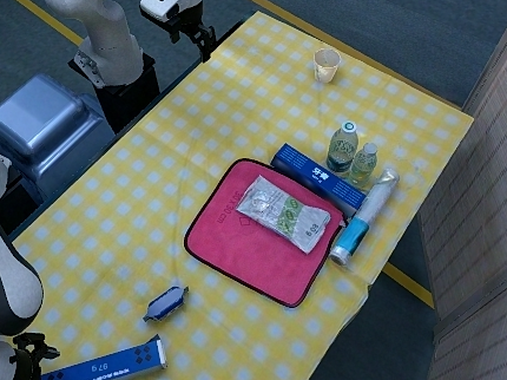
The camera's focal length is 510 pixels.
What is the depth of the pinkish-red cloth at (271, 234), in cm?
118.6
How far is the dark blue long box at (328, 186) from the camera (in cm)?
120.2
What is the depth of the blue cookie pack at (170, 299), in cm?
104.7
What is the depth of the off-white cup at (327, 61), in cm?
141.0
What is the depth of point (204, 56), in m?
1.088
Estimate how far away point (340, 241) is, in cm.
112.4
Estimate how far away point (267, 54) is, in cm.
151.4
